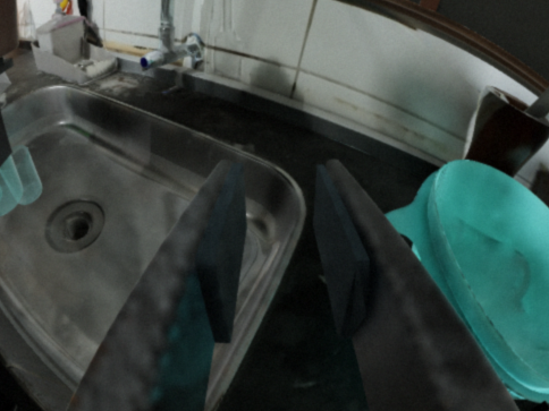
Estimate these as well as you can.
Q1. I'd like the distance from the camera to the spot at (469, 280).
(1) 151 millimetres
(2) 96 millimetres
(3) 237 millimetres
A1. 3

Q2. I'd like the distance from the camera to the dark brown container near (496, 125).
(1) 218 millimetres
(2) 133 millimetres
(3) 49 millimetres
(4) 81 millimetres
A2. 1

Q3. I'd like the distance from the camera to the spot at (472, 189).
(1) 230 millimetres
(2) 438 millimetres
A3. 1

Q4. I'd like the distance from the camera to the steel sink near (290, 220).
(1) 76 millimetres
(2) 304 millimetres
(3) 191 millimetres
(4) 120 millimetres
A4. 2

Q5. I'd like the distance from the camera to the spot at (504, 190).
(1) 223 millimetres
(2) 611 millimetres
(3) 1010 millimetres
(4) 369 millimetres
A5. 1

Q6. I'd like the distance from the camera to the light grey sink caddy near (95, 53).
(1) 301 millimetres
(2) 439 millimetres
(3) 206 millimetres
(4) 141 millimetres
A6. 2

